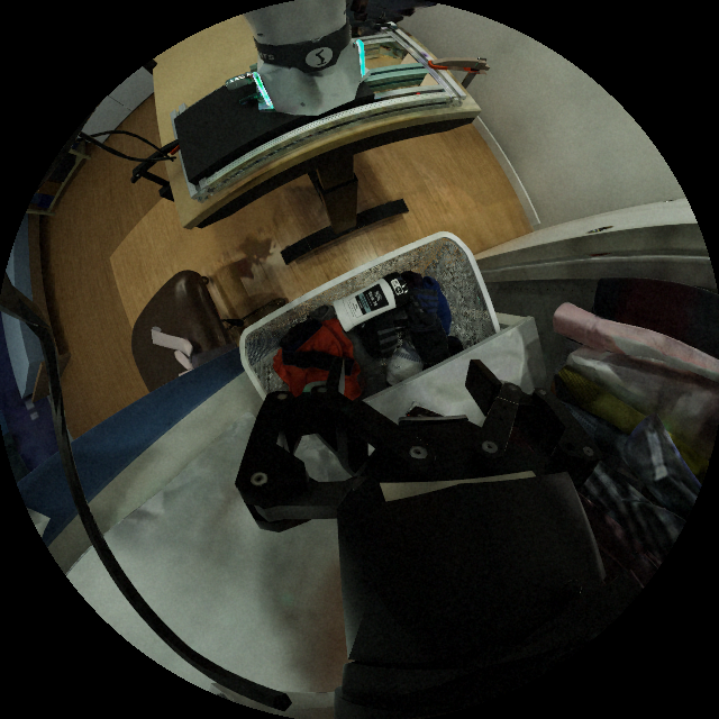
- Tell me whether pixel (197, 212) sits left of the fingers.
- Yes
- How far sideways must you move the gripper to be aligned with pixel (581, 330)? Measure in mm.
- Right by 245 mm
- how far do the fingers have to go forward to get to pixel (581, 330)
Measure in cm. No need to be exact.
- Approx. 6 cm
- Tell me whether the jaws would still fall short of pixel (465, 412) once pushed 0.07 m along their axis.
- Yes
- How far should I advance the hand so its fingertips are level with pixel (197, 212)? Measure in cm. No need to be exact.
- Approx. 25 cm
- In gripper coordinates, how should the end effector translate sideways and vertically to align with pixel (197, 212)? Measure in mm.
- Left by 315 mm, up by 172 mm
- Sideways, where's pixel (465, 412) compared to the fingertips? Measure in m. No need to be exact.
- Right by 0.15 m
